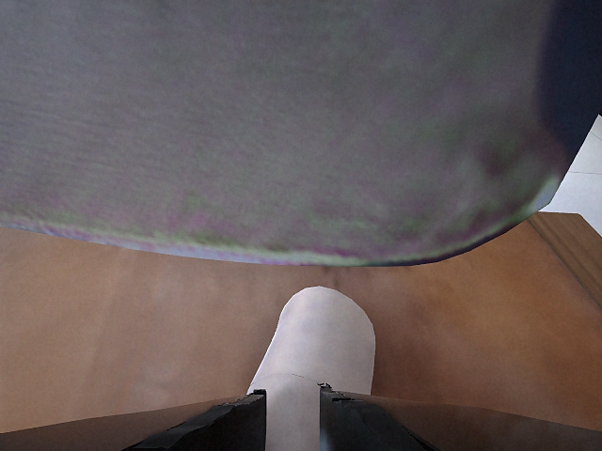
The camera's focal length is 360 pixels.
> Estimate the distance between the camera and the point at (5,240). Use cm.
13.4cm
> Estimate the distance between the camera and the point at (483,297). Use cm.
14.5cm
> Estimate the distance between the camera and the point at (326,220). Use cm.
7.5cm
> Estimate the distance between the camera and the point at (134,278). Use cm.
12.9cm
